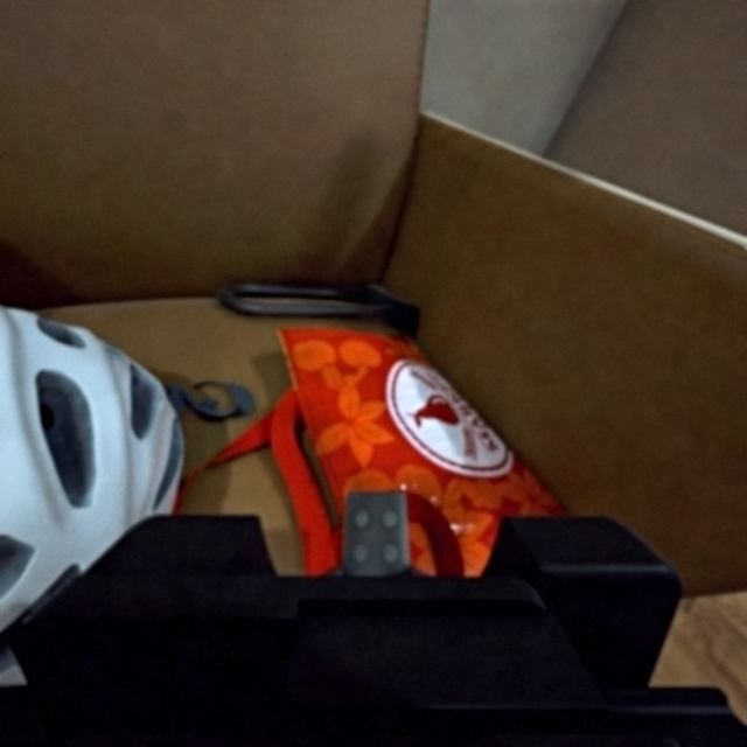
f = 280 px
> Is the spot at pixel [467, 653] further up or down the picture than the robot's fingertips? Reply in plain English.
In the picture, the spot at pixel [467, 653] appears further down.
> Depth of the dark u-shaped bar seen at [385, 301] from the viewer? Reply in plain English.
The dark u-shaped bar sits about 461 millimetres away.
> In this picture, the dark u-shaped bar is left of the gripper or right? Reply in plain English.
For the dark u-shaped bar, it's right.
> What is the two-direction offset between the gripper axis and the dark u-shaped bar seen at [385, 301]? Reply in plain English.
Move 20 millimetres right and 121 millimetres up.
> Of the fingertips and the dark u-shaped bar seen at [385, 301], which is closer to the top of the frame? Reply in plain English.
The dark u-shaped bar seen at [385, 301] is nearer the top of the frame than the fingertips.
